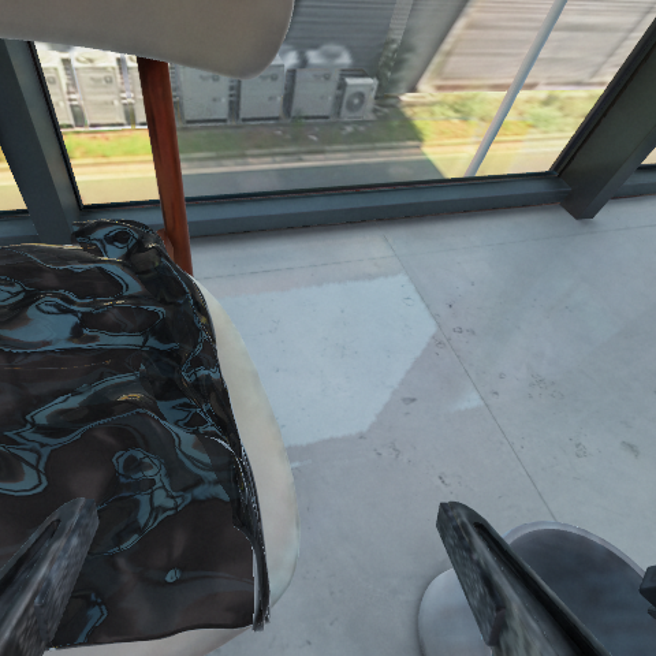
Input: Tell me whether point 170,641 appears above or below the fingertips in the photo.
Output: Below.
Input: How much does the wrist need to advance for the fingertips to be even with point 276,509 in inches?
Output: About 5.7 inches.
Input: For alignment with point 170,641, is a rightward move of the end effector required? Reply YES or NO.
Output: NO.
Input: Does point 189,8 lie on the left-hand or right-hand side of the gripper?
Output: Left.
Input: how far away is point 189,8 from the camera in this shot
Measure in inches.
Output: About 11.1 inches.
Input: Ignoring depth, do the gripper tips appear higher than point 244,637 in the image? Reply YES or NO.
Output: YES.
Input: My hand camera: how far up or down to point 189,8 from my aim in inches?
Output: 7.1 inches up.
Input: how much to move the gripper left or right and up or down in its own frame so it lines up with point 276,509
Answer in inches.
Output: 0.3 inches right, 5.7 inches down.
